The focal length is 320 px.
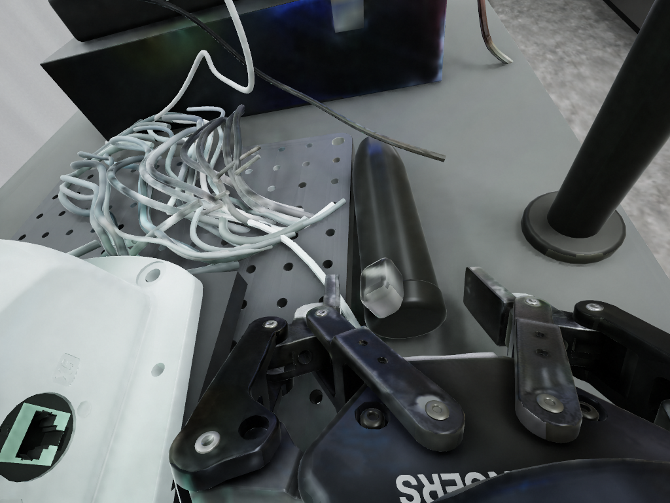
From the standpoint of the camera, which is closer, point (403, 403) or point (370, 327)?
point (403, 403)

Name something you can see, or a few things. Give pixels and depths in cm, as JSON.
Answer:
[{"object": "black cylinder", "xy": [403, 270], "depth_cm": 15.4}]

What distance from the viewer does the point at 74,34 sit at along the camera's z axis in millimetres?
328

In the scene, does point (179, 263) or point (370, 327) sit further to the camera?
point (179, 263)

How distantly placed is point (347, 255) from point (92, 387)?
0.134m

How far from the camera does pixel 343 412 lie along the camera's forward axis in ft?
0.257

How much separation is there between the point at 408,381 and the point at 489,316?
7.9 cm

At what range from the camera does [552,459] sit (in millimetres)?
64

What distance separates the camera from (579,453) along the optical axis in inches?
2.54

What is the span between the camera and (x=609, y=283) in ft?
0.558

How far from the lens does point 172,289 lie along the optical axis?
159 mm

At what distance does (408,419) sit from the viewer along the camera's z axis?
68 mm

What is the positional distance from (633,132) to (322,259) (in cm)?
15.5

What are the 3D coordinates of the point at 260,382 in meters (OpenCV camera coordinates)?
(-0.022, 0.038, 0.091)

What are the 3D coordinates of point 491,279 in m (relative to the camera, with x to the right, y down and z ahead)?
(0.071, 0.013, 0.144)

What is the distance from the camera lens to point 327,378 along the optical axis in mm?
116

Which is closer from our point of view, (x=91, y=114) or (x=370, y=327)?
(x=370, y=327)

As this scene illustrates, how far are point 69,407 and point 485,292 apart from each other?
0.538ft
